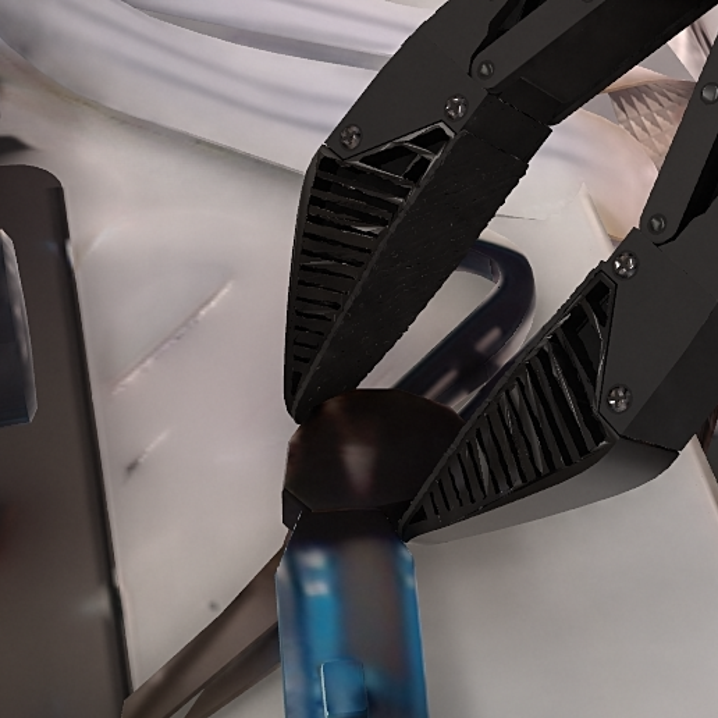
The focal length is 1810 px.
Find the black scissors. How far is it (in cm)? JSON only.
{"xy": [210, 658], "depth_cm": 36.7}
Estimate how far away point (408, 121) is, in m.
0.355
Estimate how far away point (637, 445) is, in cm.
33.4
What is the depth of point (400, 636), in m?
0.334
